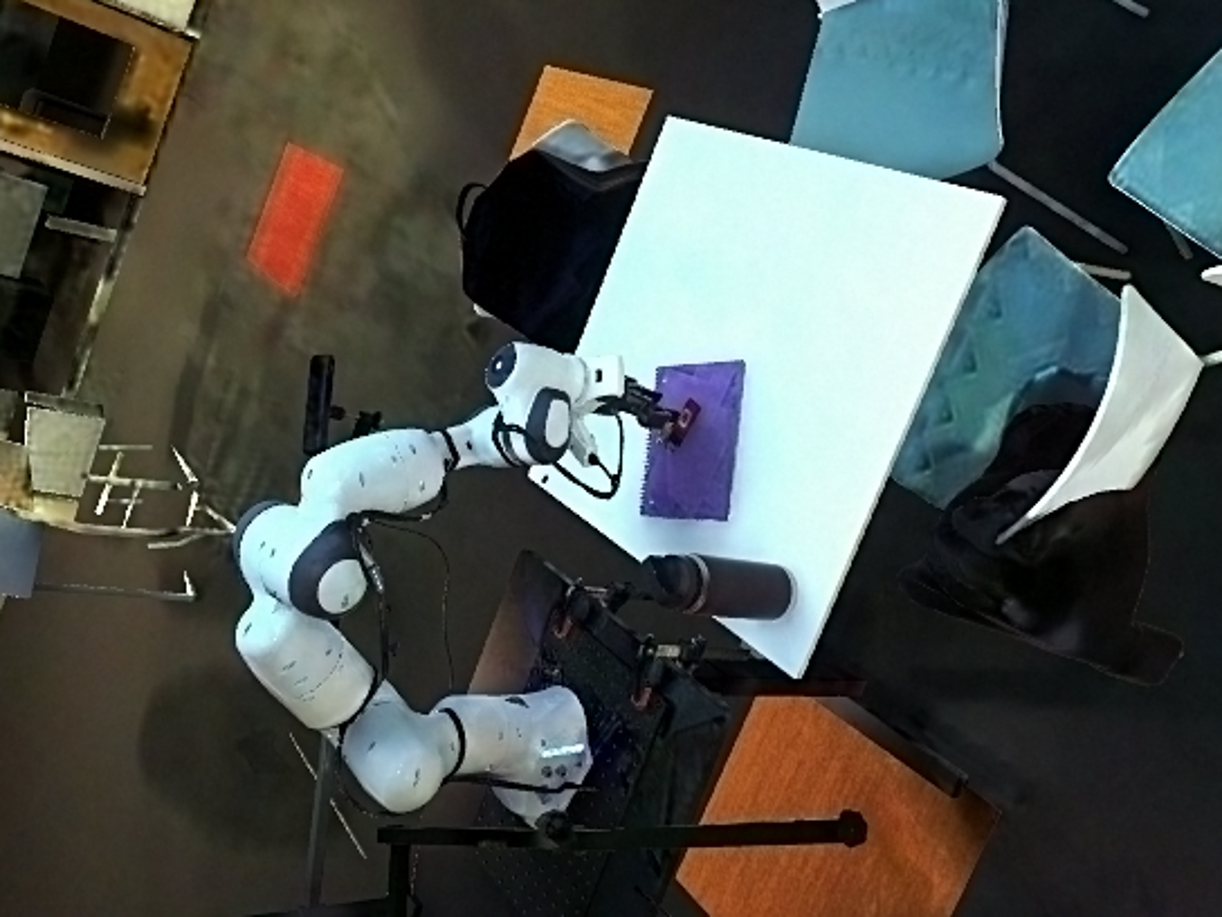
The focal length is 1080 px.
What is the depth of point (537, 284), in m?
2.048
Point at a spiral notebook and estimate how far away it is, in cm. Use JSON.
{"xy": [706, 468], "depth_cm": 179.9}
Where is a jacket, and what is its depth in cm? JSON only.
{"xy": [1088, 585], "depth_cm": 142.4}
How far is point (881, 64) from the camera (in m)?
2.056
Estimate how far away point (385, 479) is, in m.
1.369
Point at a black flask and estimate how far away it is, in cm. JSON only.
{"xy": [767, 587], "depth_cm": 157.4}
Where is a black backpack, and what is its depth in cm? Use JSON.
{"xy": [517, 241], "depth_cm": 208.0}
